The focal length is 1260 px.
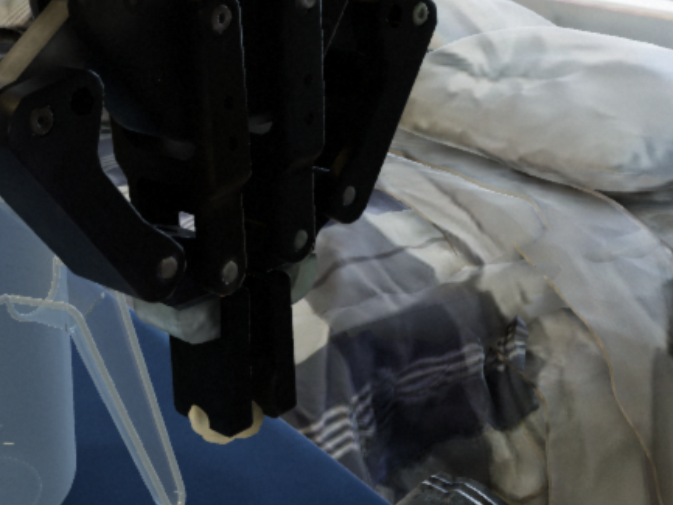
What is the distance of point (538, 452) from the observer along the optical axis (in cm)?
133.1

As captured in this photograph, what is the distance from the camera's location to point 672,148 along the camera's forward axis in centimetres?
147.9

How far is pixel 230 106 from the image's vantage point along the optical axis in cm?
26.2

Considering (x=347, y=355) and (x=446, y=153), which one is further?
(x=446, y=153)

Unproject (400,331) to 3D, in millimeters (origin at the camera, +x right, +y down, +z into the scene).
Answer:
(61, 78, 1261)

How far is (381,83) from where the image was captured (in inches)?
12.01

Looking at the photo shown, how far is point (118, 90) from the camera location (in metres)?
0.26

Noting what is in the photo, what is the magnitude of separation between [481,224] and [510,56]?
0.30 m

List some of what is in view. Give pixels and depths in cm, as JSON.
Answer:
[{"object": "white pillow", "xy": [608, 89], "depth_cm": 152.2}]

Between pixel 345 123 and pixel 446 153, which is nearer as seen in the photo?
pixel 345 123

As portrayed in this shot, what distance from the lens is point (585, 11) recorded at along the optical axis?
6.921ft

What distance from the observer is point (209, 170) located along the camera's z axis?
0.864ft

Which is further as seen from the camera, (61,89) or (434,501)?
(434,501)

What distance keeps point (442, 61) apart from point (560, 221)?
0.31m

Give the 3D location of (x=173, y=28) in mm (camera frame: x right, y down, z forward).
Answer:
(-33, -45, 254)

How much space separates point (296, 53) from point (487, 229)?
3.661ft

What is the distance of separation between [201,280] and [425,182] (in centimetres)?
119.1

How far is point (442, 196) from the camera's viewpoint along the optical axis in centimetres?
142.6
